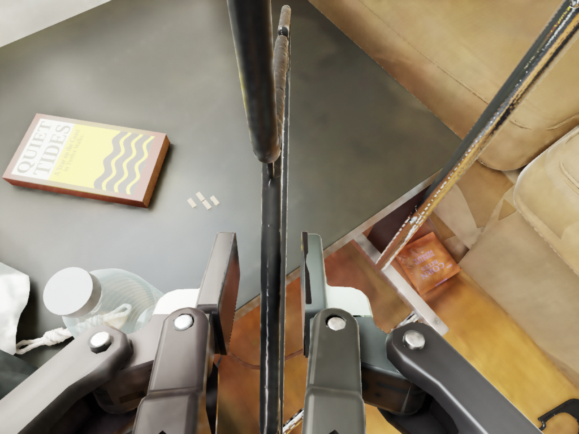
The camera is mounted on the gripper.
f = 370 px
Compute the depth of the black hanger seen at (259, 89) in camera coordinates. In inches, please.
About 2.8 inches from the camera.
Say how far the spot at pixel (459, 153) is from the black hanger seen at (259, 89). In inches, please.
Roughly 15.1 inches in a straight line.
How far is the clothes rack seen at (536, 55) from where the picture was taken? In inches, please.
Approximately 11.0 inches.
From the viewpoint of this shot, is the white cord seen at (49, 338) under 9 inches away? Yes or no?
no
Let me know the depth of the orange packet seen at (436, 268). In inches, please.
34.6 inches from the camera.
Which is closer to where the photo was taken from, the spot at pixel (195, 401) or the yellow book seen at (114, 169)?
The spot at pixel (195, 401), it seems.
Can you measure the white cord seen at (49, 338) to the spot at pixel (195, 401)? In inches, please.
I'd say 16.1 inches.
